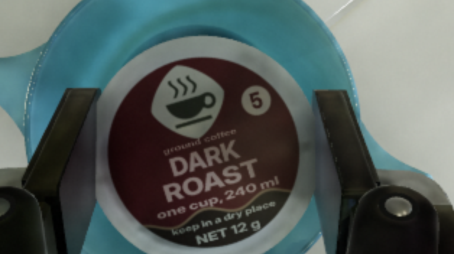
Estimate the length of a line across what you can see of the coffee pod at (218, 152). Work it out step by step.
Real size ~ 4.7 cm
Opposite edges: (96, 152), (315, 152)
Size in the image = 315 - 96 = 219 px
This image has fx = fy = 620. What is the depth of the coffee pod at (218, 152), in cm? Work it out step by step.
Depth = focal length * real size / size in the image = 620 * 4.7 / 219 = 13.3 cm
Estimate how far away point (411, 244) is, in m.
0.09
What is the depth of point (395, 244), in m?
0.09
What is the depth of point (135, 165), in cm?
13.2
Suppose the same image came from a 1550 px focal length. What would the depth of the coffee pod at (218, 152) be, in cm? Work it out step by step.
Depth = focal length * real size / size in the image = 1550 * 4.7 / 219 = 33.3 cm
